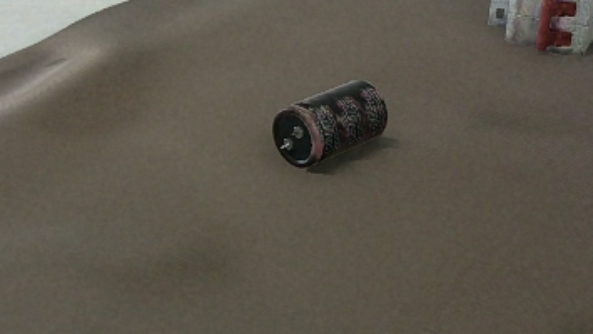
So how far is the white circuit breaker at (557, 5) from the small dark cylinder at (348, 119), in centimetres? around 19.1 cm
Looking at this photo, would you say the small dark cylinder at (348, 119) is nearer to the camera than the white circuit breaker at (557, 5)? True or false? true
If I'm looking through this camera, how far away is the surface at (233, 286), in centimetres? around 45.5 cm
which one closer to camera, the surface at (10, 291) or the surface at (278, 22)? the surface at (10, 291)
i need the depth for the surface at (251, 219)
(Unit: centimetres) around 50.1 cm
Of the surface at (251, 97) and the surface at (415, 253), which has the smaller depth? the surface at (415, 253)
